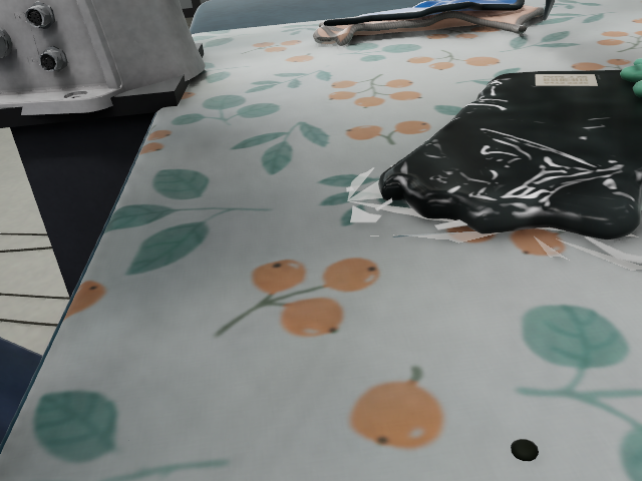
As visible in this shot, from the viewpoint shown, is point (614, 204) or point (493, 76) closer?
point (614, 204)

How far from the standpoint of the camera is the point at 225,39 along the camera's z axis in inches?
25.50

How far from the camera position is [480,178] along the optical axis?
0.863 feet

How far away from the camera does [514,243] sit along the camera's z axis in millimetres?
235

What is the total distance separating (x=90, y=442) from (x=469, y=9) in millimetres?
523

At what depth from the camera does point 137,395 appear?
17.9 cm

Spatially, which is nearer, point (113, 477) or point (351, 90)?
point (113, 477)

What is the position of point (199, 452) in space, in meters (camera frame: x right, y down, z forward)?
(-0.032, 0.055, 0.158)

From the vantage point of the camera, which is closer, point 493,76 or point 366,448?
point 366,448

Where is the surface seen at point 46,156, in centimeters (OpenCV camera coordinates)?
(-21.2, -6.5, 47.2)

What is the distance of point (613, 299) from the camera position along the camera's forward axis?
0.199 meters

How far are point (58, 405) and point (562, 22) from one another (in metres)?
0.558

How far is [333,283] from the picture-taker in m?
0.222

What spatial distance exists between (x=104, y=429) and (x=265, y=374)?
47 mm

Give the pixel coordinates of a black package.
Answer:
[578,185]

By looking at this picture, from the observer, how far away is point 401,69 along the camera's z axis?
0.476 m

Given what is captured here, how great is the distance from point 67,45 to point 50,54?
0.014 metres

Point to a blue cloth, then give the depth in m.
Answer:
(440, 7), 0.548 m

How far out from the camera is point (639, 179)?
25.3cm
